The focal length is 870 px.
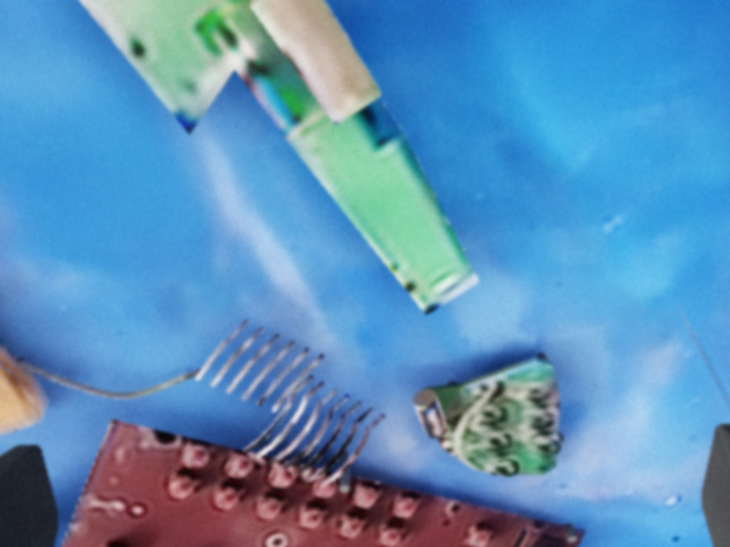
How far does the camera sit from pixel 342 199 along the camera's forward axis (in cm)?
20.1

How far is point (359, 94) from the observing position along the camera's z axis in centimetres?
17.6

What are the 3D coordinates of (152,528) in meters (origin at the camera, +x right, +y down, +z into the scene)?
(-0.061, 0.074, 0.253)

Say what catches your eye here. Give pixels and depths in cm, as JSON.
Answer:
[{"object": "dark red circuit board", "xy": [206, 537], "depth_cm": 25.8}, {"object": "small green circuit board", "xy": [502, 424], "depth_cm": 25.4}, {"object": "long green circuit board", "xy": [291, 51], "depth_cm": 16.9}]

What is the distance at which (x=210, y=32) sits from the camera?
0.175 m

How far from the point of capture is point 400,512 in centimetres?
26.7

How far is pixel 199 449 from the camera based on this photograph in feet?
0.797

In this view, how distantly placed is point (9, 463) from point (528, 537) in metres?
0.209

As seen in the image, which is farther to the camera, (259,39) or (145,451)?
(145,451)

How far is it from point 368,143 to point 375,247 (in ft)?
0.093

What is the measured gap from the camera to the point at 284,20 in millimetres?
165

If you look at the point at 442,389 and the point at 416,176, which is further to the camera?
the point at 442,389

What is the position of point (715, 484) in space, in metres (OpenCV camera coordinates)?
(0.046, 0.028, 0.114)

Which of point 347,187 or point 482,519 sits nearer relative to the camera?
point 347,187

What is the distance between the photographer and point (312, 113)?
188mm

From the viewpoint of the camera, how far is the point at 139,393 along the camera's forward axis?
0.245m

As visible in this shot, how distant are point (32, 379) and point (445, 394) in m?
0.115

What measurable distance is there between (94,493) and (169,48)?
13.1cm
